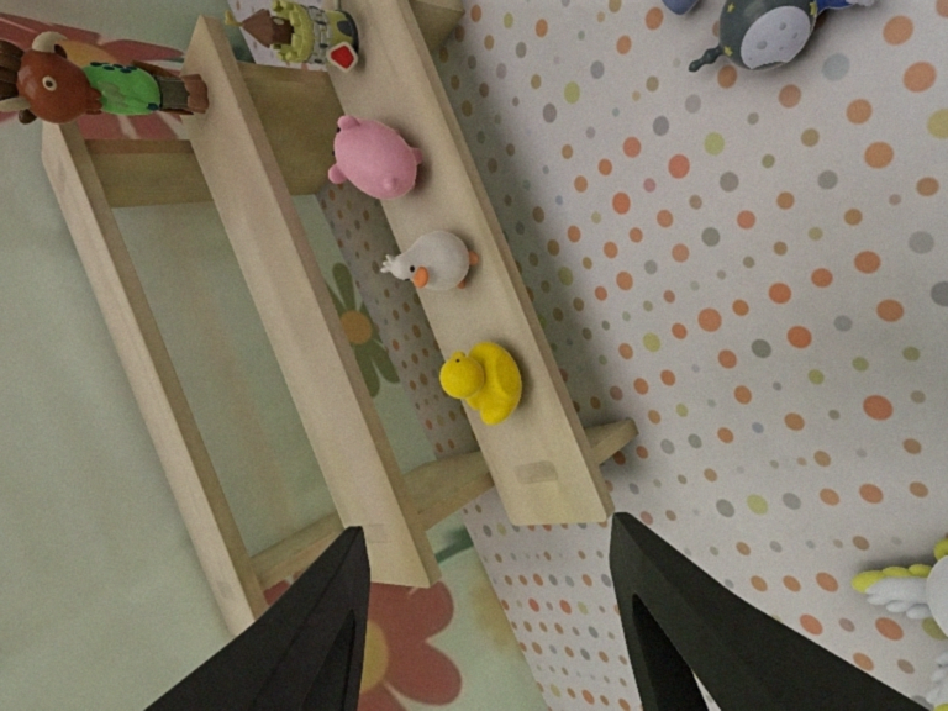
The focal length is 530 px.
**Question:** Relative to my fingertips, how far to the side is the pink pig figurine at pixel (362, 156)?
**Answer:** 4.9 cm to the left

**Question:** In the wrist camera, up or down from the end effector centerline, how far is the wooden display shelf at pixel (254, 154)?
**Answer:** 5.8 cm up

**Question:** Relative to the hand, does the castle tower figurine at pixel (306, 30) fall on the left or right?
**Answer:** Left

**Question:** Which vertical way does the arm shift, in its camera's picture, to aim straight at the castle tower figurine at pixel (306, 30)?
**Answer:** Up

